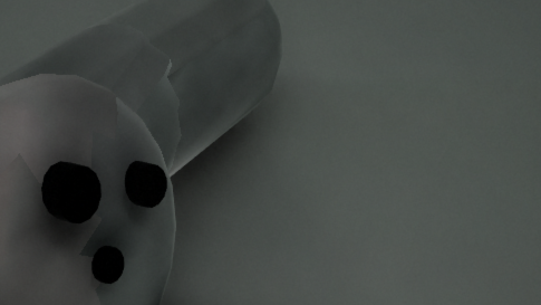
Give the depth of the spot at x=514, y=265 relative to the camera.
63.2 cm

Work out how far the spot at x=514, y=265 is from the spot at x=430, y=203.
2.6 cm

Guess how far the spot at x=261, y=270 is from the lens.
62.6 cm

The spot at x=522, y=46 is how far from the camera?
69.5 cm

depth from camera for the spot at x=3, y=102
56.0 cm

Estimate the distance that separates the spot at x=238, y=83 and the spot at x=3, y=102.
8.6 cm

